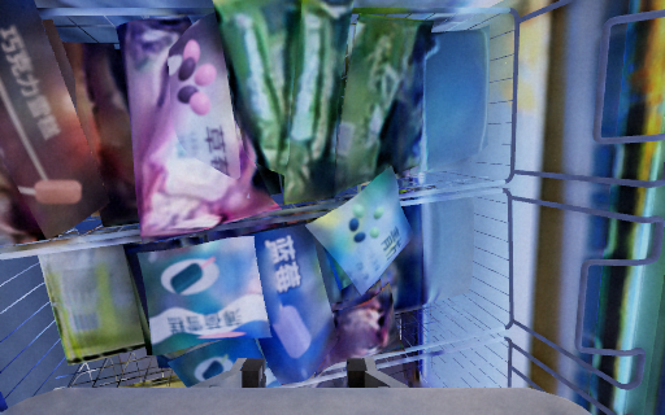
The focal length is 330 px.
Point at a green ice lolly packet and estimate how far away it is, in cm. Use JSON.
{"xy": [320, 103], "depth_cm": 30.6}
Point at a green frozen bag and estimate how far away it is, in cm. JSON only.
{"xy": [394, 73], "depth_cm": 32.0}
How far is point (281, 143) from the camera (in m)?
0.310
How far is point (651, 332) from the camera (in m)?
0.300
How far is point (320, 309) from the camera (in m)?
0.315
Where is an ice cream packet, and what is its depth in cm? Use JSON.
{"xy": [214, 279], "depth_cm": 27.7}
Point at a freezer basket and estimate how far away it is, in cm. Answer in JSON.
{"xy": [607, 180], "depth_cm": 28.7}
